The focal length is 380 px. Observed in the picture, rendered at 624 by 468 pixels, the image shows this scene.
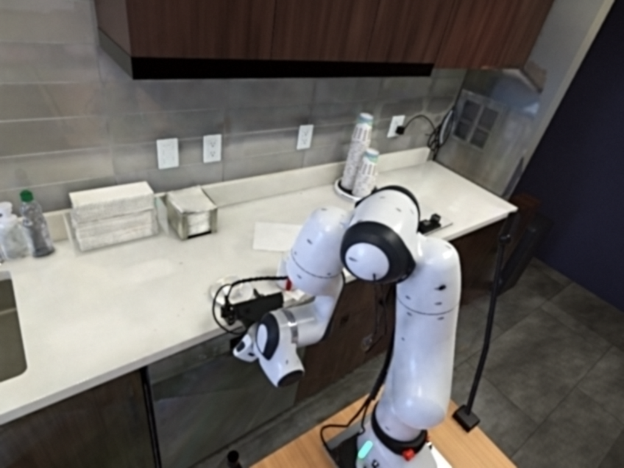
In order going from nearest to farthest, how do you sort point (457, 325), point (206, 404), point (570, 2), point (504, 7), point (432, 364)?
point (432, 364)
point (206, 404)
point (504, 7)
point (570, 2)
point (457, 325)

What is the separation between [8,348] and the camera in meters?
1.135

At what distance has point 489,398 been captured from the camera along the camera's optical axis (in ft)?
7.018

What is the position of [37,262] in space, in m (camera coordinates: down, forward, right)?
(0.091, 1.200, -0.863)

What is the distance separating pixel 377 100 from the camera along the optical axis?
1.866m

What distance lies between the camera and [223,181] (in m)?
1.590

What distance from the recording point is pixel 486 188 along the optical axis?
2239 millimetres

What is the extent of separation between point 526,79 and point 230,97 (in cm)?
150.8

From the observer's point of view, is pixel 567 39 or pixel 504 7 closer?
pixel 504 7

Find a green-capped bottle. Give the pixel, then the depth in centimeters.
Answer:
[33,216], 114.5 centimeters

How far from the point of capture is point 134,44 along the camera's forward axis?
0.858 m

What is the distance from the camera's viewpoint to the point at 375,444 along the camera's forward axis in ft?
2.931

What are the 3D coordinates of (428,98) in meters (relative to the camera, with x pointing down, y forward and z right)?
(-0.742, 2.089, 0.635)

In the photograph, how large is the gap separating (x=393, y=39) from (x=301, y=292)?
0.913m

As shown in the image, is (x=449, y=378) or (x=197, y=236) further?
(x=197, y=236)

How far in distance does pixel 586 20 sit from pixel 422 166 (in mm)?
1001

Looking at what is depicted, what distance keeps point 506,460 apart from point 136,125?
1.490 metres

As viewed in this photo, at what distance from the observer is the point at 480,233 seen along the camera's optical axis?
202.3 cm
